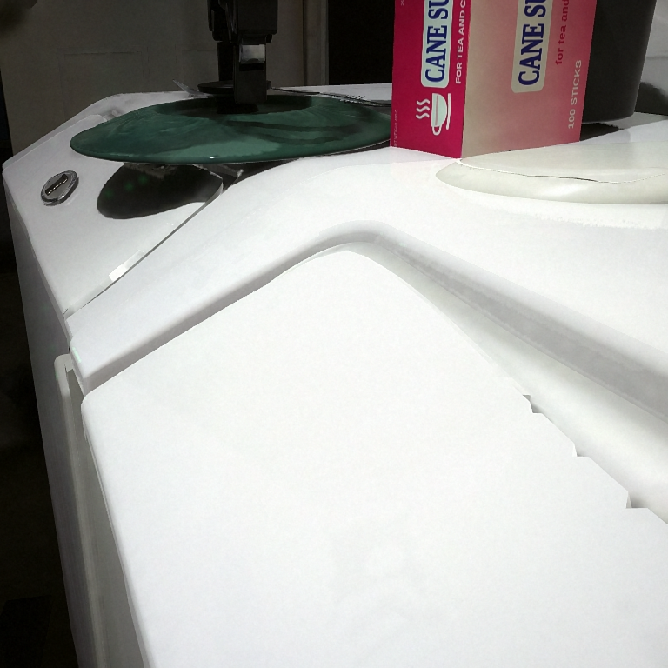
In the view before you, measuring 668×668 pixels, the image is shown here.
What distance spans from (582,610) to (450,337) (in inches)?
4.13

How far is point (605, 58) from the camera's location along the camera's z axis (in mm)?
575

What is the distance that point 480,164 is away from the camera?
354 mm

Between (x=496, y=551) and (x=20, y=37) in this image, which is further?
(x=20, y=37)

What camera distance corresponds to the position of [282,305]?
312 mm

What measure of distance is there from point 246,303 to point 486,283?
4.52 inches

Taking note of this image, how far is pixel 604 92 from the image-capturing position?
0.587 meters

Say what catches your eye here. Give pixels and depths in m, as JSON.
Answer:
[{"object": "green pot lid", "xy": [262, 130], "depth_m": 0.489}, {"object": "flat white disc", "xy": [606, 165], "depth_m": 0.335}]

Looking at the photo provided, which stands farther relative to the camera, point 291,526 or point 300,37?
point 300,37

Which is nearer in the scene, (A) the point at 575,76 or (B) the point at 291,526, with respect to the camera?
(B) the point at 291,526

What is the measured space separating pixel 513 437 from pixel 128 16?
206.4 centimetres

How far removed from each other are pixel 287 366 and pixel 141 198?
31.9 centimetres

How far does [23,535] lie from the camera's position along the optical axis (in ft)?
5.373

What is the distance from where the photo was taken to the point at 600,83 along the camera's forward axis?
0.582 m

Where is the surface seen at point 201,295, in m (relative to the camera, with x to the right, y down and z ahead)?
(-0.061, -0.018, 0.355)

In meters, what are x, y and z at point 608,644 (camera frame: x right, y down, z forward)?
(0.051, 0.058, 0.144)

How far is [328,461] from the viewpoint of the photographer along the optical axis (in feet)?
0.734

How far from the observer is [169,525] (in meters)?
0.236
